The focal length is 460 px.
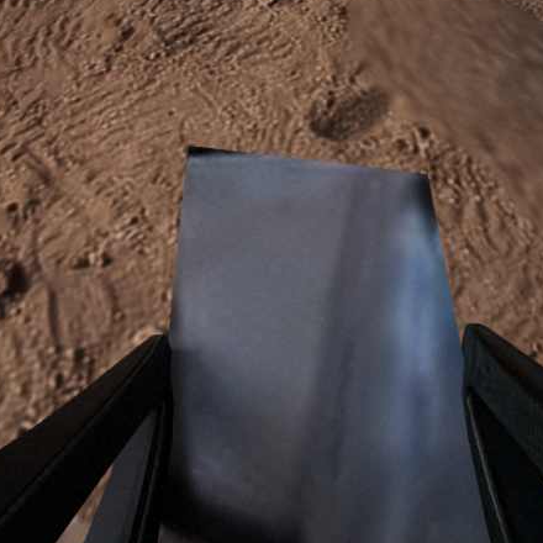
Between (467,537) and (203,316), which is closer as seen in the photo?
(467,537)

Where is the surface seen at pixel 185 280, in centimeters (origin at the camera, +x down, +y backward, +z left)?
(0.2, -11.2, 2.0)

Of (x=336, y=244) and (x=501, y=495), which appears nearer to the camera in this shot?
(x=501, y=495)

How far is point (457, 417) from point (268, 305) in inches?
1.80

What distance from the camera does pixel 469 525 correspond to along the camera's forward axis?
0.087m

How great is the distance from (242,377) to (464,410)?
46mm

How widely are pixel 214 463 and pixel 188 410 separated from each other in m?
0.012

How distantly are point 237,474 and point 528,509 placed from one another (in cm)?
5.2

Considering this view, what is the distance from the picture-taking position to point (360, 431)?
0.311ft

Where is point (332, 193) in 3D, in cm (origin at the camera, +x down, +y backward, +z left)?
(-2.1, -11.7, -1.6)

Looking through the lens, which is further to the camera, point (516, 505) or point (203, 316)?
point (203, 316)

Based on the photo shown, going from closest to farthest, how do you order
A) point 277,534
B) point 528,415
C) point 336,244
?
point 528,415 → point 277,534 → point 336,244

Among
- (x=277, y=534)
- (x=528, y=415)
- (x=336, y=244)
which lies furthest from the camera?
(x=336, y=244)

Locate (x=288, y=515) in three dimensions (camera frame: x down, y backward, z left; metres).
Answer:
(0.045, -0.091, -0.004)

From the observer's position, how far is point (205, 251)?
0.375 feet

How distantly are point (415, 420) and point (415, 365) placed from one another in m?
0.011

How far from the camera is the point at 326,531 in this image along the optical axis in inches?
3.51

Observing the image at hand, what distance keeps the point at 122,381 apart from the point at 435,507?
0.061m

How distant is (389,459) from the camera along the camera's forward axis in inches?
3.63

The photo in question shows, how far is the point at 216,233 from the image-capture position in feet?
0.380

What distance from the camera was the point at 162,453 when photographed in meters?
0.093

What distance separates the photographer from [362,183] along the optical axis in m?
0.117

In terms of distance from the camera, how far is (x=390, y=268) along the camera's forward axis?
10.7cm
